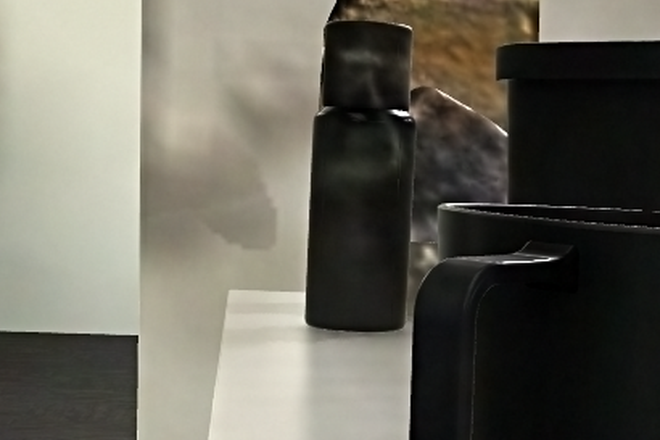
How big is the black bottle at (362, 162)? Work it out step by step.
Actual size ≈ 22.2 cm
Opposite edges: (355, 331), (369, 21)
Size in the image = √((369 - 355)² + (331 - 21)²) = 310 px
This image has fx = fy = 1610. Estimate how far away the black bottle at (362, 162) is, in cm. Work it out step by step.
Depth = focal length × actual size / size in the image = 1610 × 22.2 / 310 = 115.3 cm
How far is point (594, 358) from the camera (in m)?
0.28
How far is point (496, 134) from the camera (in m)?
1.43
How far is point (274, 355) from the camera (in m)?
1.01
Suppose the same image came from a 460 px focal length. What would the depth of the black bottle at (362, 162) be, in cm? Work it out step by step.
Depth = focal length × actual size / size in the image = 460 × 22.2 / 310 = 32.9 cm
